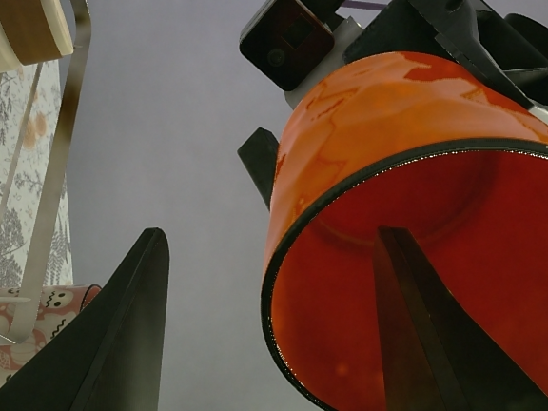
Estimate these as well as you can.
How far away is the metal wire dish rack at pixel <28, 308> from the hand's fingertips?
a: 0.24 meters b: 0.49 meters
a
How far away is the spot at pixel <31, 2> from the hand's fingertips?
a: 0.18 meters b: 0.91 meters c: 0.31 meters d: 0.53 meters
c
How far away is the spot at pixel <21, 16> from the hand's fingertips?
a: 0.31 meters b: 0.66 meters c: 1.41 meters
a
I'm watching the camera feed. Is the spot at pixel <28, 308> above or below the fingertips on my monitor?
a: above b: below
b
